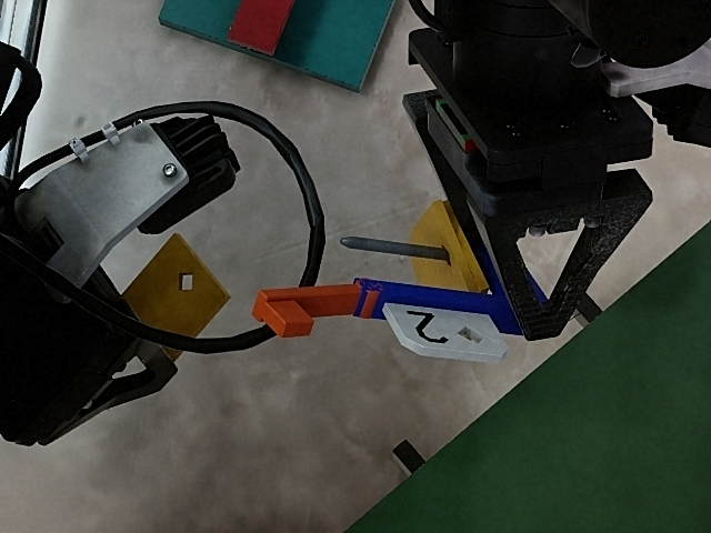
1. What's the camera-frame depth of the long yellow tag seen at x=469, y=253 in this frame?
0.92 meters
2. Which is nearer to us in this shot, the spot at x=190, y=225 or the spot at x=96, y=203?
the spot at x=96, y=203
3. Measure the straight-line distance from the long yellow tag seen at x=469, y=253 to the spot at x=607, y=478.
0.15 meters
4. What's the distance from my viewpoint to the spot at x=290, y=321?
0.83 meters
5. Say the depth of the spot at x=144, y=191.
0.91 meters
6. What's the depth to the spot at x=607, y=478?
1.01 meters
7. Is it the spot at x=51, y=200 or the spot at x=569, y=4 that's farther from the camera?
the spot at x=51, y=200
